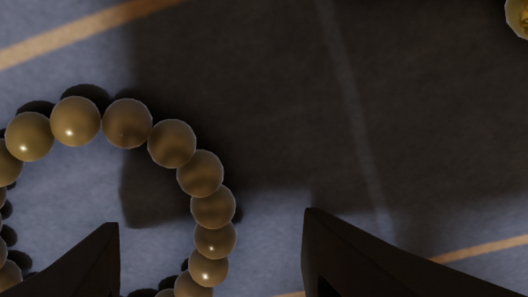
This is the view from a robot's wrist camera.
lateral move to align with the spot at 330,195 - right 0.026 m
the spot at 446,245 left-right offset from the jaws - right 0.057 m
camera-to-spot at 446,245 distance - 0.144 m
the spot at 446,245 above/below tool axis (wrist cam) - down 0.011 m
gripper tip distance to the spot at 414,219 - 0.048 m
